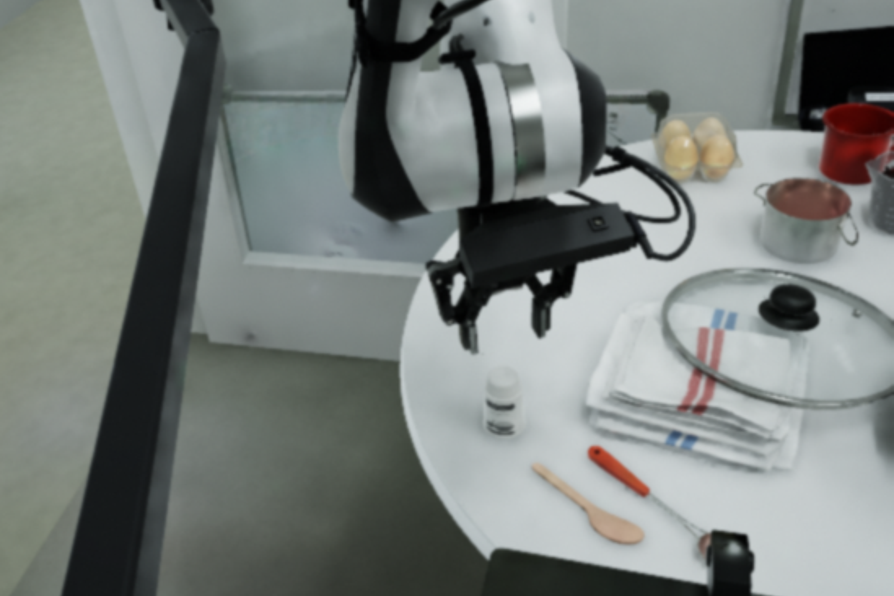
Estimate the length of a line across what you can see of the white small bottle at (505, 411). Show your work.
True size: about 4.0 cm
Edges: (483, 411), (524, 411)
Size in the image = 524 - 483 = 41 px
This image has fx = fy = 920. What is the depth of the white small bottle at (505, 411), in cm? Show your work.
Depth = focal length * true size / size in the image = 920 * 4.0 / 41 = 89.8 cm
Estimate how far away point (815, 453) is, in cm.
87.6
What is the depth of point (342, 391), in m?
2.049
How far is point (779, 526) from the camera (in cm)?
81.6
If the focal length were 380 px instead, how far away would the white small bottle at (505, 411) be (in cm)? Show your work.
Depth = focal length * true size / size in the image = 380 * 4.0 / 41 = 37.1 cm
